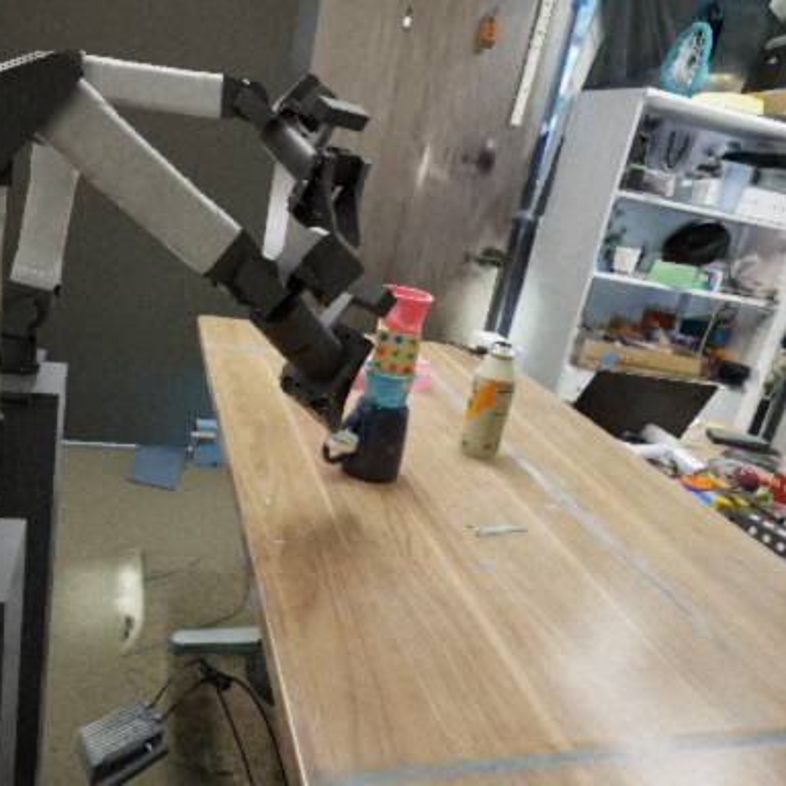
Please work out how wide the bottle at pixel (496, 389) is.
Options: 3 centimetres | 7 centimetres

7 centimetres

How far away does the wooden cube at pixel (400, 351) sit from the point where this was shot?
Options: 179 centimetres | 340 centimetres | 94 centimetres

94 centimetres

Along whichever side is longest, how long is the bottle at pixel (496, 389)?
Options: 38 centimetres | 77 centimetres | 19 centimetres

19 centimetres

